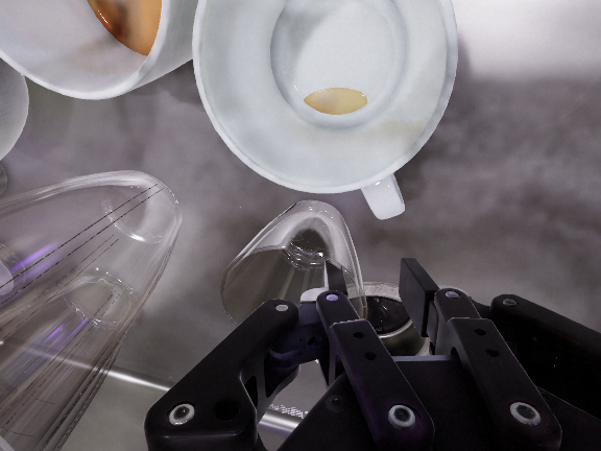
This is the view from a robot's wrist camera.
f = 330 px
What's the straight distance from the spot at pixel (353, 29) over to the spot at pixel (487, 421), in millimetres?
164
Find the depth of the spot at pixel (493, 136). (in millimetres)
176
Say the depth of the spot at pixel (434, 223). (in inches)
8.3
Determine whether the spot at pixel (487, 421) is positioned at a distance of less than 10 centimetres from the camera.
yes
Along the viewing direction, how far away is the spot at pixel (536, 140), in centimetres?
17.2
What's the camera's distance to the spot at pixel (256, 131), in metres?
0.149
